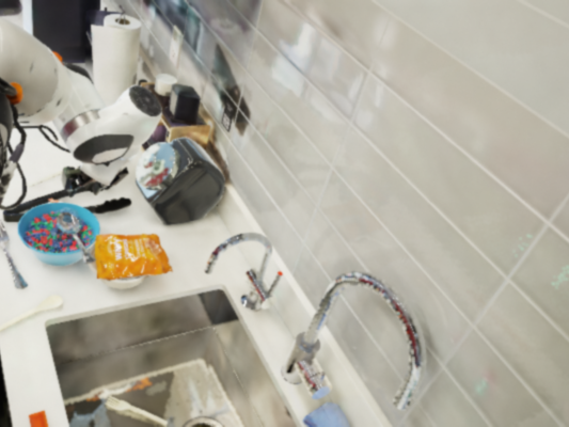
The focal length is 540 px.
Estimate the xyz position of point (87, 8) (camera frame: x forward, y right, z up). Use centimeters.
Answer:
(184.6, -68.1, 70.9)

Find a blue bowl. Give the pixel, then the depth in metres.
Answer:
(21,230), 1.201 metres

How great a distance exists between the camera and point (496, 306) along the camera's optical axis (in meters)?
0.78

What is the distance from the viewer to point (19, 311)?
1.10m

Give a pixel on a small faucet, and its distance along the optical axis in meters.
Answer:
(262,287), 1.216 meters

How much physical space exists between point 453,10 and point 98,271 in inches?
33.30

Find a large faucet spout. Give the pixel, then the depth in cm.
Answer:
(404,397), 89.3 cm

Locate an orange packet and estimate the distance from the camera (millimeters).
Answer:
(141, 249), 1200 millimeters

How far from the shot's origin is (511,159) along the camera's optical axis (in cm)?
72.4

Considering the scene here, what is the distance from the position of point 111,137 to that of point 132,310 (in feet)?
1.49

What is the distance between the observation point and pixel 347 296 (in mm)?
1073

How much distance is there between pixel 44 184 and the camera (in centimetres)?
141.6

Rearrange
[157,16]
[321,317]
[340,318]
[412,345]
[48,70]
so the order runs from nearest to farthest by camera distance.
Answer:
[48,70], [412,345], [321,317], [340,318], [157,16]

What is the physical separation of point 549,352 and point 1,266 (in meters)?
1.08

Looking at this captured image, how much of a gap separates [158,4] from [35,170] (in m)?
0.69

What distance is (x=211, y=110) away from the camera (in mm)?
1501

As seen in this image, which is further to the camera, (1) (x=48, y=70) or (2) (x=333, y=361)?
(2) (x=333, y=361)

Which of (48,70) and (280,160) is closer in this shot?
(48,70)

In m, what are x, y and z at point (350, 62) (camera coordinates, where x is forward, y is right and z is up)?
(0.975, 0.119, 0.271)

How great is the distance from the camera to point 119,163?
1.04m

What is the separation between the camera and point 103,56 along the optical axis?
5.141 ft
